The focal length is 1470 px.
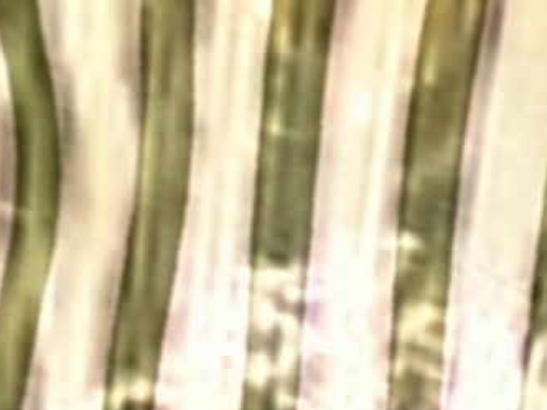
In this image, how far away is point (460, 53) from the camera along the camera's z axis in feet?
0.78

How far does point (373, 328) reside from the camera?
0.26 m

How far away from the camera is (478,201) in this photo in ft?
0.81

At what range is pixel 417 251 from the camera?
251 mm

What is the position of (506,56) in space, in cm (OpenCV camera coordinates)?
(3.8, -2.4, 23.8)

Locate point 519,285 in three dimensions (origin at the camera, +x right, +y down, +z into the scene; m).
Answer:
(0.043, 0.014, 0.253)

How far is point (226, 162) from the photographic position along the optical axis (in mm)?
246

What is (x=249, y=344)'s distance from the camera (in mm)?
258

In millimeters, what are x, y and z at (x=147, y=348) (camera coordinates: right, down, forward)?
(-22, 25, 259)

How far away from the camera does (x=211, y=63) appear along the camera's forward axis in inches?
9.45

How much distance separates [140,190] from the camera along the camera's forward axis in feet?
0.81

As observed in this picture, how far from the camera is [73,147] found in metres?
0.25
